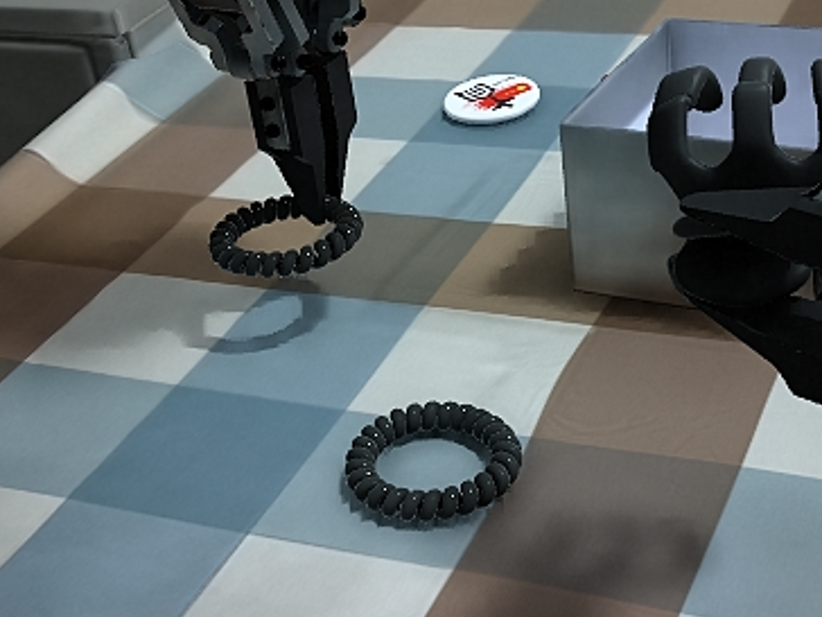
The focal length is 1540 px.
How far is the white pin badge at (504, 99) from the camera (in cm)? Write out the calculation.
Actual size ~ 4.3 cm
Edges: (444, 99), (537, 99)
Apparent size = 537 - 444 = 93 px
Depth = focal length * actual size / apparent size = 1540 * 4.3 / 93 = 71.2 cm
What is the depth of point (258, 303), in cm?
56.6
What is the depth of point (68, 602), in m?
0.433
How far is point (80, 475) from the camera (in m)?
0.485
